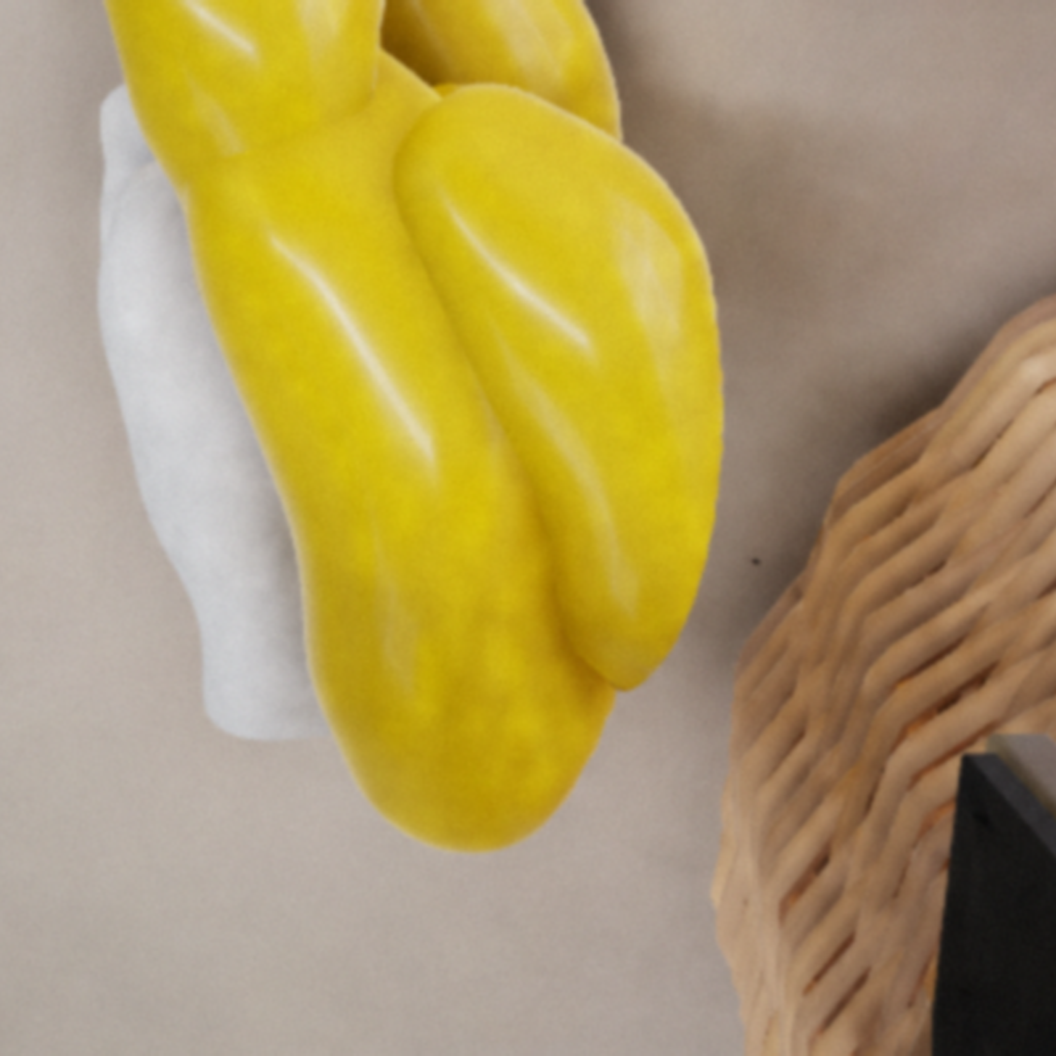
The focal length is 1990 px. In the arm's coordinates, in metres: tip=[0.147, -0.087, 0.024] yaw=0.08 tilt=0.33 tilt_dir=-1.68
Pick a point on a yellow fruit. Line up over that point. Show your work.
Yellow fruit: pixel (450, 450)
Where the gripper would land: (397, 479)
Gap right in the picture ≈ 0.004 m
Gap up in the picture ≈ 0.003 m
Picture right, in the arm's axes = (cos(yaw), sin(yaw)) = (cos(0.08), sin(0.08)) = (0.997, 0.080)
Picture up, in the arm's axes = (-sin(yaw), cos(yaw)) = (-0.080, 0.997)
Move = gap right * picture right + gap up * picture up = 0.004 * (0.997, 0.080) + 0.003 * (-0.080, 0.997) = (0.004, 0.003) m
New position = tip + move = (0.147, -0.087) + (0.004, 0.003) = (0.151, -0.084) m
Distance to move = sqrt(0.004^2 + 0.003^2) = 0.005 m
Lined up to begin with (within 0.02 m)? 0.005 < 0.02, so yes
